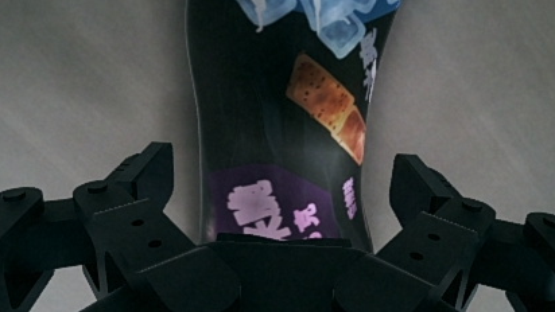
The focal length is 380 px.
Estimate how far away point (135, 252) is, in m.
0.070
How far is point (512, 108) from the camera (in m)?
0.187
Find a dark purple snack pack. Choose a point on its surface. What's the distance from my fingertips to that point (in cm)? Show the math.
Where the fingertips would meet: at (282, 165), depth ≈ 15.4 cm
Dark purple snack pack: at (292, 53), depth ≈ 15.2 cm
Ahead = object depth - fingertip depth = 15.2 - 15.4 = -0.2 cm
Right of the fingertips ≈ 0.4 cm
Down from the fingertips ≈ -4.5 cm
Distance = sqrt(ahead^2 + right^2 + down^2) = sqrt((-0.2)^2 + 0.4^2 + (-4.5)^2) = 4.5 cm
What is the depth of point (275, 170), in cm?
16.4
